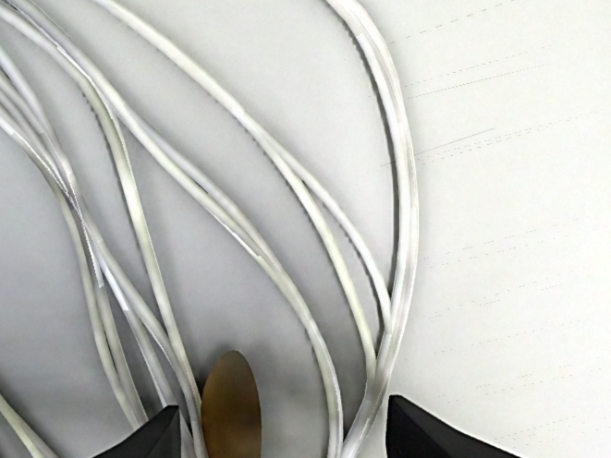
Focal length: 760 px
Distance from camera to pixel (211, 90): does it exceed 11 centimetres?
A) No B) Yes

B

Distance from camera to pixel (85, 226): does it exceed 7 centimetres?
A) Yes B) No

A

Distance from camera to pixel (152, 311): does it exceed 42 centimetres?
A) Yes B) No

B

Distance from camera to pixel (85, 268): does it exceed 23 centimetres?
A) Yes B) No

B

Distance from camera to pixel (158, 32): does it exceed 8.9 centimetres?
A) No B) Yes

B

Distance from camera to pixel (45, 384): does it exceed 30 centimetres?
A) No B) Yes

A

